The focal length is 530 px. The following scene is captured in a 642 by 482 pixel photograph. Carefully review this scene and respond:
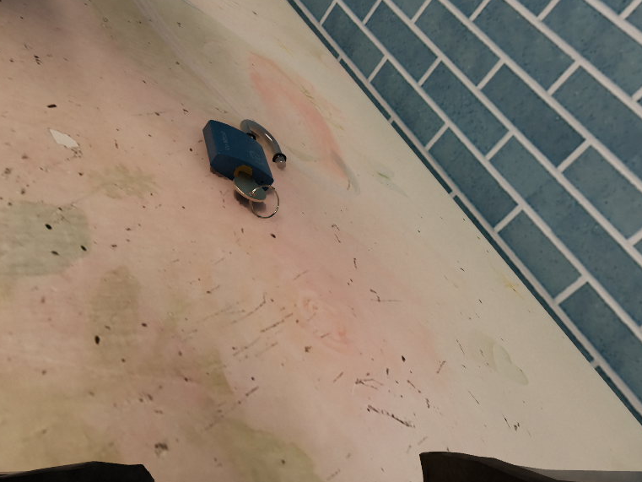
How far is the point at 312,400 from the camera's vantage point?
0.21 metres

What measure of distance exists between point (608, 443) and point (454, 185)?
0.30m

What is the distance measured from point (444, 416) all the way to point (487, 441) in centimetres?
3.0

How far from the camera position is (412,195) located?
479 mm

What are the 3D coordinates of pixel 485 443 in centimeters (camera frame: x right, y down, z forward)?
(8.5, 10.4, 26.7)

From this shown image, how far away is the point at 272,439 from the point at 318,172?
23.2 cm

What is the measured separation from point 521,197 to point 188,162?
351mm

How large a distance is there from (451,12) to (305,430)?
0.52 meters

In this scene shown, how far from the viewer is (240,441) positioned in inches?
7.02

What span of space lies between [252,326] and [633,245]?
1.221 feet

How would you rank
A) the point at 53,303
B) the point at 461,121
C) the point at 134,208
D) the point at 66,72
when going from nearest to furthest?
the point at 53,303, the point at 134,208, the point at 66,72, the point at 461,121

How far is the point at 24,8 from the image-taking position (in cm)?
29.9

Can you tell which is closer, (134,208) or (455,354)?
(134,208)

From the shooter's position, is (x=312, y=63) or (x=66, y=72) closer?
(x=66, y=72)

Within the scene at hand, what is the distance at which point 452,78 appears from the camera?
22.82 inches

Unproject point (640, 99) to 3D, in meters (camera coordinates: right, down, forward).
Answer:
(0.273, -0.121, 0.454)

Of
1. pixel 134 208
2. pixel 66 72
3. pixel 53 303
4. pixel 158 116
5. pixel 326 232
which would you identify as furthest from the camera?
pixel 326 232

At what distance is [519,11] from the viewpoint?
0.54 meters

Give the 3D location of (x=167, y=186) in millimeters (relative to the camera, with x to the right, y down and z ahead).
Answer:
(-73, -26, 261)

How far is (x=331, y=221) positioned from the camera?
0.34 m

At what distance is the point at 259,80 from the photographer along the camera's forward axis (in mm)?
447

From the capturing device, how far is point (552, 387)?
368 millimetres

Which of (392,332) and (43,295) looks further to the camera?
(392,332)
